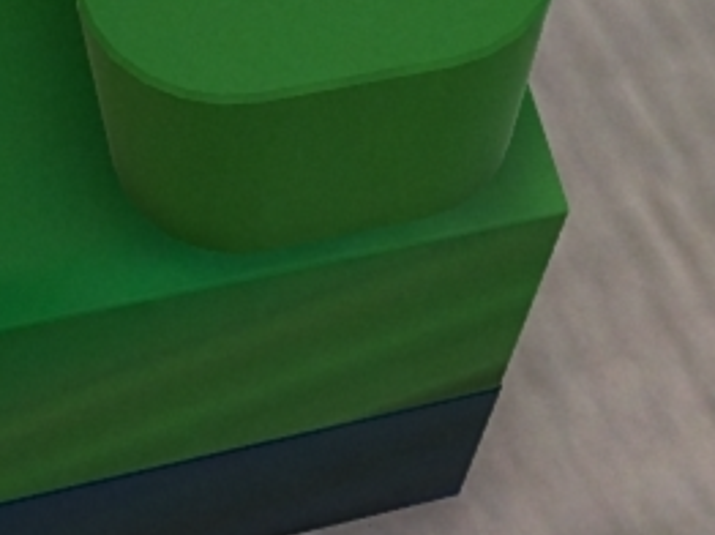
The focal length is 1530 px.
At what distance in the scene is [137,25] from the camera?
86 millimetres

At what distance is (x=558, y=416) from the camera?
0.179m

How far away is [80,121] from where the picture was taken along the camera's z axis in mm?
107

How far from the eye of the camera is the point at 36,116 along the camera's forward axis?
107 millimetres

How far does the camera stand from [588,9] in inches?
7.92

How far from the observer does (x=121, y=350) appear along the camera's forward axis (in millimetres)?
109

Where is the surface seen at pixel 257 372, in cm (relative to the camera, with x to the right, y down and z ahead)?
(-0.8, 0.8, 12.0)

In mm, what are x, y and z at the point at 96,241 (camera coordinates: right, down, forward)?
(-17, -2, 103)

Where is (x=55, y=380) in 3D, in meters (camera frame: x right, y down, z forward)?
(-0.021, 0.008, 0.111)

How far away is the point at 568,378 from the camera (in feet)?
0.592

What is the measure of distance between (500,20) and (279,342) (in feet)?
0.120

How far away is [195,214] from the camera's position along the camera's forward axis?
3.88 inches

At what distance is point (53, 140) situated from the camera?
0.348 feet
